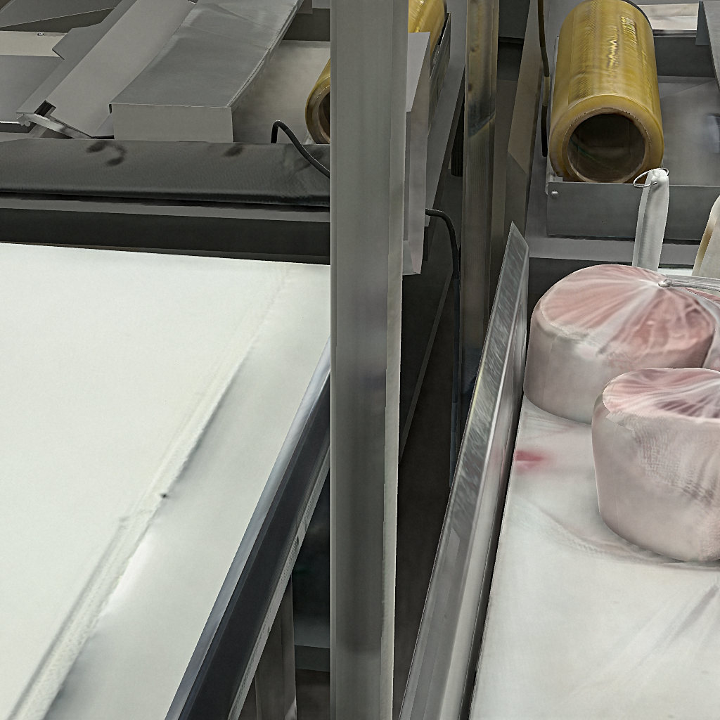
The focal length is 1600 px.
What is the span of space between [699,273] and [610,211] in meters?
0.157

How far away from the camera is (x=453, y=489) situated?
97.6 cm

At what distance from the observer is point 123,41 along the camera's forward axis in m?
1.774

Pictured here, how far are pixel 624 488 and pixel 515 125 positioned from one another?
49.9cm

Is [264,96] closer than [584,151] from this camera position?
No

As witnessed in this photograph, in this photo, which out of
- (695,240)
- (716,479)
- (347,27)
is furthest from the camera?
(695,240)

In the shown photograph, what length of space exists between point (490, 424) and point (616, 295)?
196 mm

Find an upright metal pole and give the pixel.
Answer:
(364, 240)

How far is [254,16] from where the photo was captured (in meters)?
1.807

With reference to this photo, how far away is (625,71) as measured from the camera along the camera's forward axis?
1511 mm

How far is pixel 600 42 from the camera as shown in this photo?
1.596 meters

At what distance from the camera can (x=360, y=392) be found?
64.0 centimetres

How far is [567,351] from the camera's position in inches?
47.37

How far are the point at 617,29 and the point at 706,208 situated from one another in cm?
27.9

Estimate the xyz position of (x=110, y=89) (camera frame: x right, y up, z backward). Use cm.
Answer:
(-26.0, 28.1, -166.3)

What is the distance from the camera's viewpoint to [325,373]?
111.2 cm

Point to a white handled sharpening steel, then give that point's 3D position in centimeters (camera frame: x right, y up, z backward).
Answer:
(655,187), at (24.1, 14.1, -130.7)

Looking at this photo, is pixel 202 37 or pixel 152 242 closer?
pixel 152 242

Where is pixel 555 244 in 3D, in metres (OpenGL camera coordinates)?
(0.180, 0.106, -1.469)
